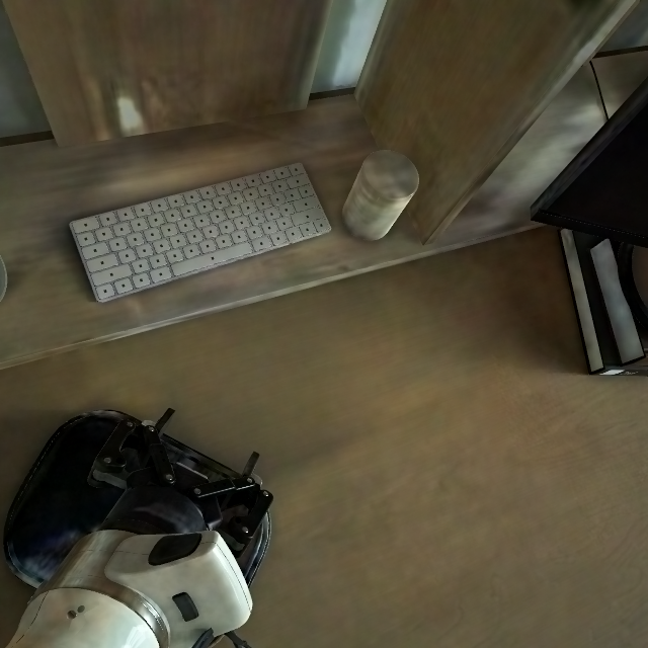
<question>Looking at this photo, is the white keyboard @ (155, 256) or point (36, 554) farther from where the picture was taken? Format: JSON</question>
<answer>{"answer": "white keyboard @ (155, 256)"}</answer>
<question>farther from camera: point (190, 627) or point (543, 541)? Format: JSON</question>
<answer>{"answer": "point (543, 541)"}</answer>
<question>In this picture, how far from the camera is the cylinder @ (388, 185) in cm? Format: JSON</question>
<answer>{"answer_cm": 57.9}</answer>
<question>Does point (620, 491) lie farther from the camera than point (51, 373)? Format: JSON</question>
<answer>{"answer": true}</answer>
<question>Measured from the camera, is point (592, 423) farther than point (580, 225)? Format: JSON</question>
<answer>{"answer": true}</answer>
